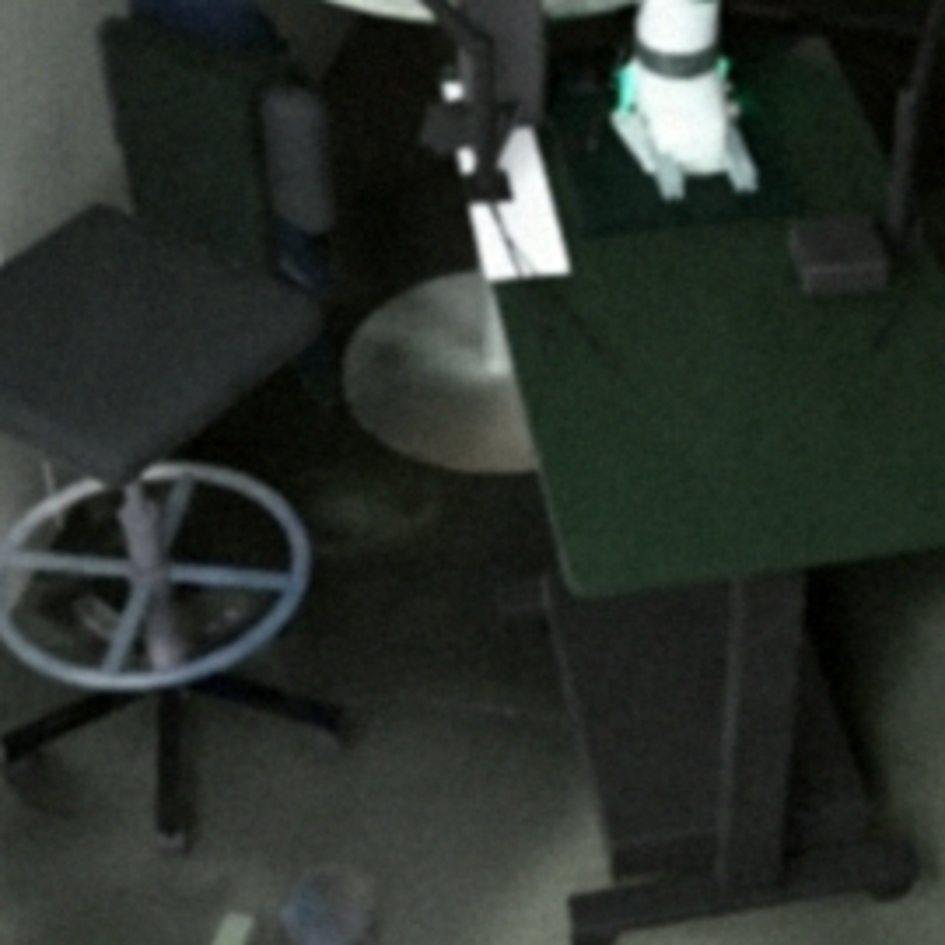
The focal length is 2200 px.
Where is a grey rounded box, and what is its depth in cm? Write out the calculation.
Location: (845, 260)
Opposite edges: (795, 259), (884, 250)
Span in pixels = √((884 - 795)² + (259 - 250)²) = 89 px
Actual span ≈ 12.1 cm
Distance from the camera = focal length × actual span / span in pixels = 2200 × 12.1 / 89 = 299.1 cm
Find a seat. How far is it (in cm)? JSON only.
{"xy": [127, 344], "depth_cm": 303.8}
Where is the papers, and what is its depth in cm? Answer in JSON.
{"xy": [523, 215], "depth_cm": 302.7}
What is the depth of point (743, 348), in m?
2.843
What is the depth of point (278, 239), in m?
3.151
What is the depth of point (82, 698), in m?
3.530
